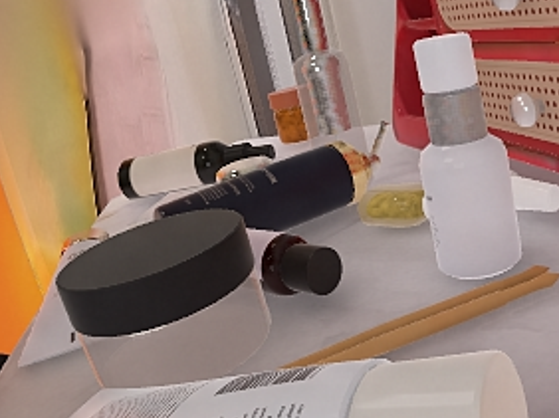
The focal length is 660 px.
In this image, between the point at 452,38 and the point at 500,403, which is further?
the point at 452,38

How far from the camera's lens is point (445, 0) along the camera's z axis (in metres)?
0.359

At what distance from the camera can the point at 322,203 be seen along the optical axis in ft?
1.305

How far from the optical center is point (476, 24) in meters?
0.330

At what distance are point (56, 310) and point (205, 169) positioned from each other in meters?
0.255

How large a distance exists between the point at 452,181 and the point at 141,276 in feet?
0.418

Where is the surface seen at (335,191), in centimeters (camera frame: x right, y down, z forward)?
(3.4, -1.1, 40.0)

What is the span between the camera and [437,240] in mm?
278

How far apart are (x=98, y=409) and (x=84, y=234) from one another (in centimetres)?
21.7

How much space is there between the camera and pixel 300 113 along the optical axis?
0.677m

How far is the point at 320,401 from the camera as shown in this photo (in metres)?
0.142

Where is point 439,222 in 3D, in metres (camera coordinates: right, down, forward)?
(0.067, 0.006, 0.272)

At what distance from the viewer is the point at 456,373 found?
0.129m

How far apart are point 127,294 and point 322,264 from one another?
0.091 metres

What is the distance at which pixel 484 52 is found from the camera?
33.5 centimetres

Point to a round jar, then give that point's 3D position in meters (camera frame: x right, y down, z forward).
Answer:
(179, 345), at (-0.038, 0.050, 0.239)
